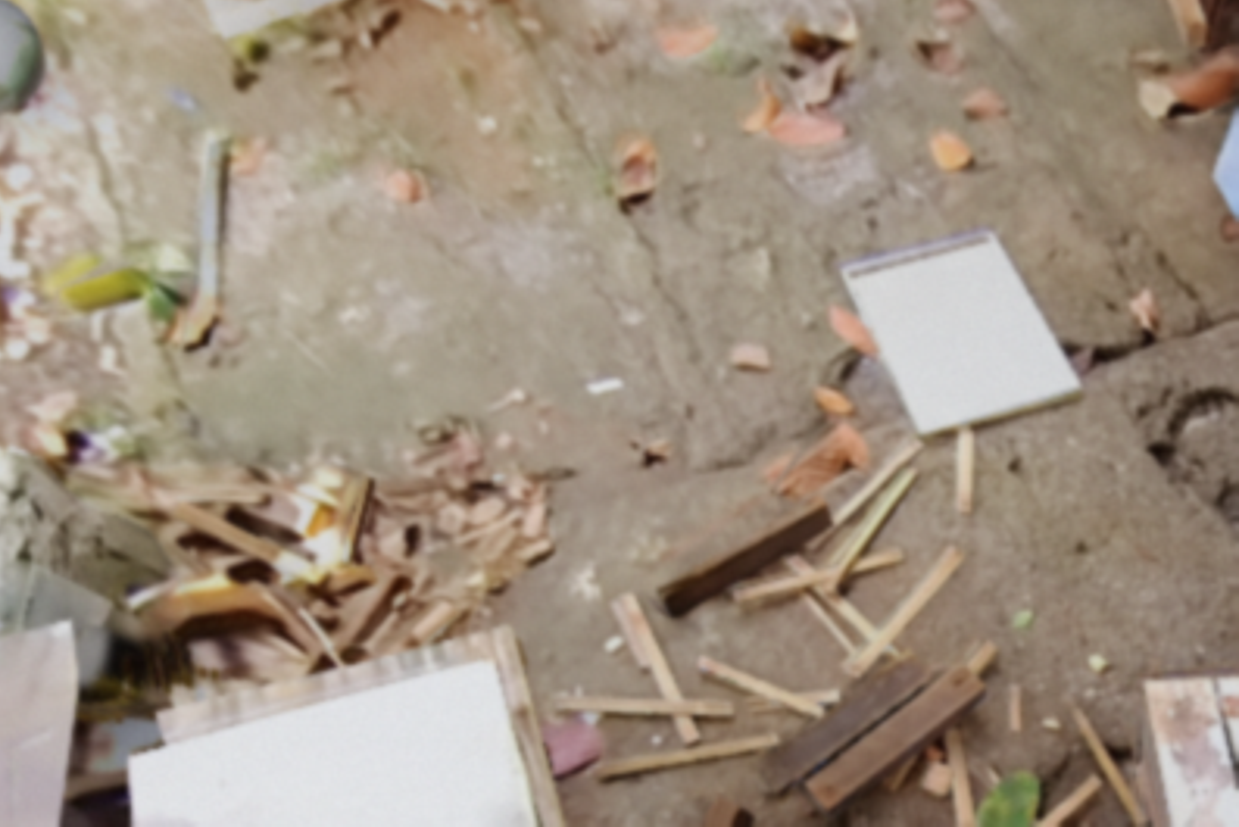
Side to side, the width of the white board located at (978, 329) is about 0.27 m.
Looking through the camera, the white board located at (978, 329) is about 2.80 m away.
